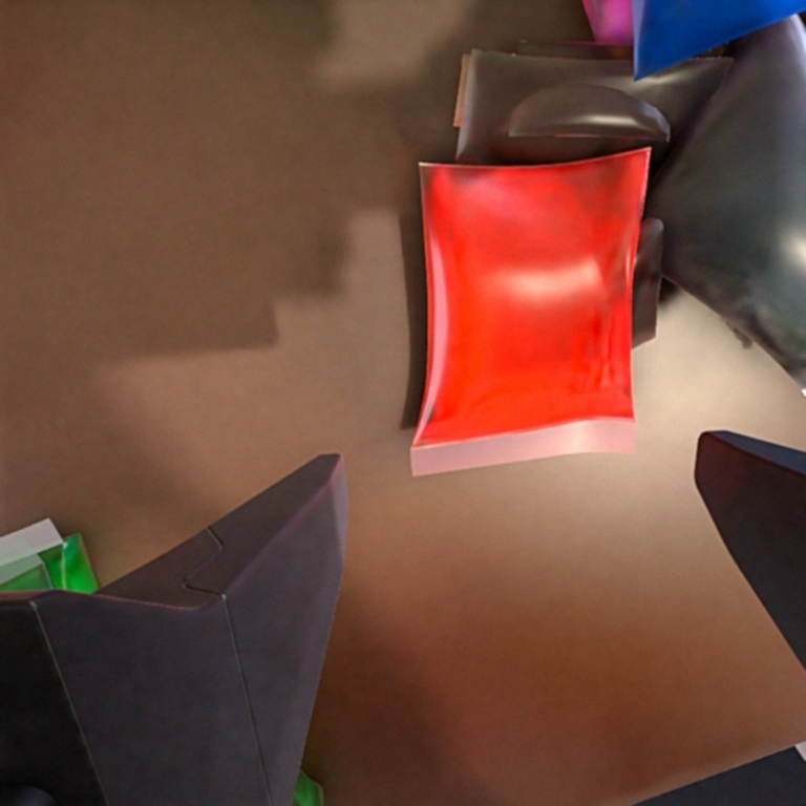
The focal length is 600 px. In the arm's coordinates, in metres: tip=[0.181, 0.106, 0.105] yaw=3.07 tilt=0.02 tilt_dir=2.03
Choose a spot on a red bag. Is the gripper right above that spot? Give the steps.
Red bag: at (525, 287)
Where the gripper would land: (492, 396)
Offset right in the image ≈ 0.007 m
Offset up in the image ≈ 0.028 m
Image right, in the arm's axes = (cos(yaw), sin(yaw)) = (cos(3.07), sin(3.07)) = (-0.997, 0.072)
Image up, in the arm's axes = (-sin(yaw), cos(yaw)) = (-0.072, -0.997)
Move = offset right · image right + offset up · image up = 0.007 · (-0.997, 0.072) + 0.028 · (-0.072, -0.997) = (-0.009, -0.027) m
New position = tip + move = (0.181, 0.106) + (-0.009, -0.027) = (0.172, 0.079) m
Length of the move = √((-0.009)² + (-0.027)²) = 0.028 m
Lined up (within 0.02 m)? 0.028 ≥ 0.02, so no
